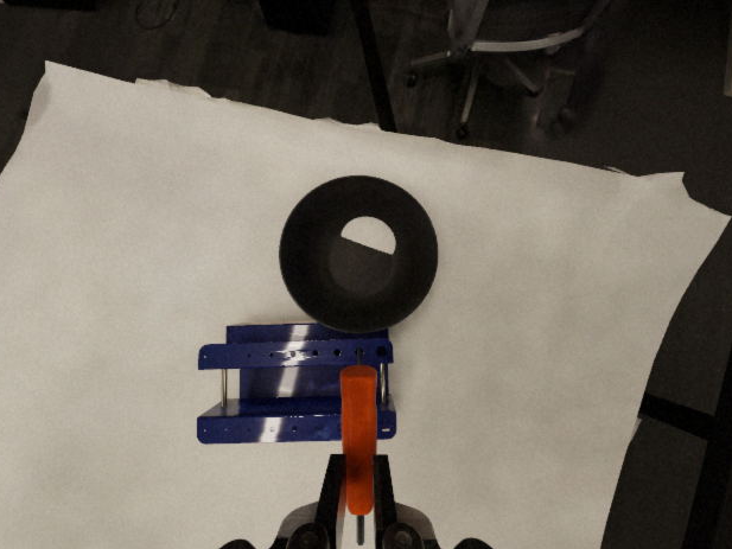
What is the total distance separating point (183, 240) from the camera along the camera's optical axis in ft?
1.085

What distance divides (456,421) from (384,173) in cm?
32.8

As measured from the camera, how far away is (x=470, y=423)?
1.009 ft

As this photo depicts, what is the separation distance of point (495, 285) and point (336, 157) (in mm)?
267

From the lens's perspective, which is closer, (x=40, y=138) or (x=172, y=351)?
(x=172, y=351)

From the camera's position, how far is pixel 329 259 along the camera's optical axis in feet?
1.063

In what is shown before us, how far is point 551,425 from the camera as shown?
0.307m

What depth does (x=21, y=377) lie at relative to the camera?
1.025 ft

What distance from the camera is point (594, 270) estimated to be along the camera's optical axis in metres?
0.303

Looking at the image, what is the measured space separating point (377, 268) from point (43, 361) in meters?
0.451

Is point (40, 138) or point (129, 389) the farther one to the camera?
point (40, 138)

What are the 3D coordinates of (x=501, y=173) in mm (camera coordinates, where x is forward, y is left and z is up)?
(313, -172, 129)

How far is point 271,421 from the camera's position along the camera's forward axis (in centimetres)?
23.1

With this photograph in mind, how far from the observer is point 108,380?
312 millimetres

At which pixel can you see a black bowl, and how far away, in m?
[374, 280], 0.321 m

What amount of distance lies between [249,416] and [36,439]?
322 millimetres

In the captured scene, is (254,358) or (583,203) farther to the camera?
(583,203)

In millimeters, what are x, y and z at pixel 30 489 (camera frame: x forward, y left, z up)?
(299, 416, -265)
